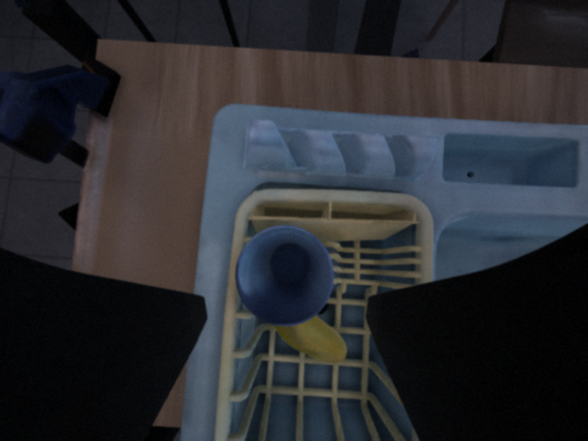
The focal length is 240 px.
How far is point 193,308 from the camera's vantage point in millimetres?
87

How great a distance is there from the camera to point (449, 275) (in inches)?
8.39

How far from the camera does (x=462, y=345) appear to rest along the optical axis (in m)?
0.05

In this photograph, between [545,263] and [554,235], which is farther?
[554,235]

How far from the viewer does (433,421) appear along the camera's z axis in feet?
0.18

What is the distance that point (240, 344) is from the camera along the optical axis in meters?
0.16

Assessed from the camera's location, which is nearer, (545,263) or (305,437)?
(545,263)

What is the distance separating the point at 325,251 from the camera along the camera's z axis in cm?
11.9

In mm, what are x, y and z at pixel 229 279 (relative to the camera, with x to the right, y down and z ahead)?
(-41, 38, 150)

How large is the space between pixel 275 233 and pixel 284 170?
1.97 inches

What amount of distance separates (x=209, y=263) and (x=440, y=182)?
0.17 meters

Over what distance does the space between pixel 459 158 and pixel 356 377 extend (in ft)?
0.69

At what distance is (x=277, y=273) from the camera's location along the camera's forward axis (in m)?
0.18

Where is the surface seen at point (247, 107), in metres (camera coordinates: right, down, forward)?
(-0.033, -0.080, 0.168)

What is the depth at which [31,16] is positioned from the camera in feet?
1.80

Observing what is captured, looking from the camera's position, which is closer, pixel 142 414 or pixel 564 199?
pixel 142 414

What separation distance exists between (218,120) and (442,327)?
0.17 meters
